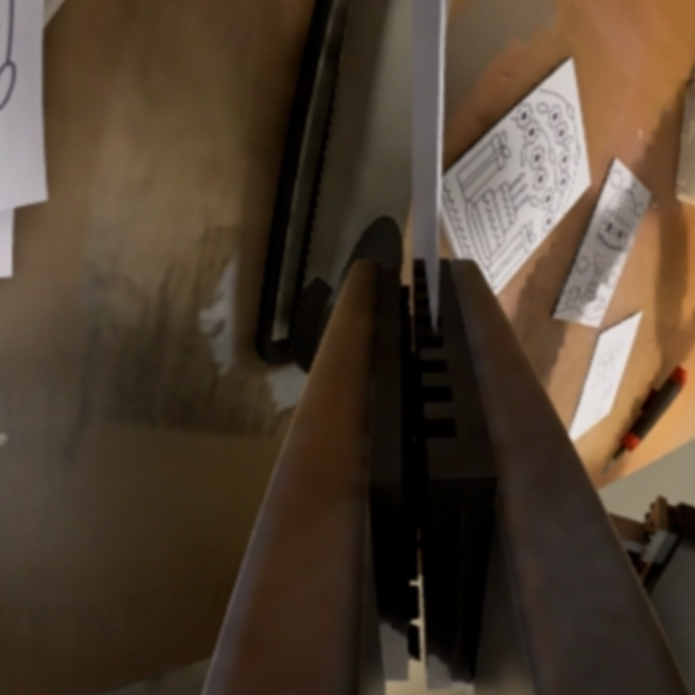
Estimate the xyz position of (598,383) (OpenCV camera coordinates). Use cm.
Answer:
(23.2, 3.2, 50.9)

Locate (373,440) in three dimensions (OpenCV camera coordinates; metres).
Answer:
(0.002, 0.006, 0.037)

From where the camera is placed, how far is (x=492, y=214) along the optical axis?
28.8cm

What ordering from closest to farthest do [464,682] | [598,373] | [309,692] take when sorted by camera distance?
1. [309,692]
2. [464,682]
3. [598,373]

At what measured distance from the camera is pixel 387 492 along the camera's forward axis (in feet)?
0.11

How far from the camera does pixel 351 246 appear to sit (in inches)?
7.30

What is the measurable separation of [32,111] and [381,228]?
0.369 ft

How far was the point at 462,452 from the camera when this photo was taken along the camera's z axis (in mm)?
34

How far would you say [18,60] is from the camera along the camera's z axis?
0.379 feet

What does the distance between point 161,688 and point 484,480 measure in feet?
1.84

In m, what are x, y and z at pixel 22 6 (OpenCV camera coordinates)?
(-0.079, -0.081, 0.110)

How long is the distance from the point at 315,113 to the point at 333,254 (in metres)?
0.05

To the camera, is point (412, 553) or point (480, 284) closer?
point (412, 553)

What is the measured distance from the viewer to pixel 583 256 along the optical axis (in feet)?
1.24

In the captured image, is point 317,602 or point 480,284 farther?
point 480,284

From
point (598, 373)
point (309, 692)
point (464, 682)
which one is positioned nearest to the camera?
point (309, 692)

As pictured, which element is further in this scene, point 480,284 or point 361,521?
point 480,284

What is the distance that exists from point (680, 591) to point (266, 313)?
0.28 metres

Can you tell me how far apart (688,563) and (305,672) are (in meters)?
0.33

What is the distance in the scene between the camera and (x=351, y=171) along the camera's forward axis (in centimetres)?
17.7

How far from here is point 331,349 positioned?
0.05 meters

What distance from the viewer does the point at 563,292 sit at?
37.9cm
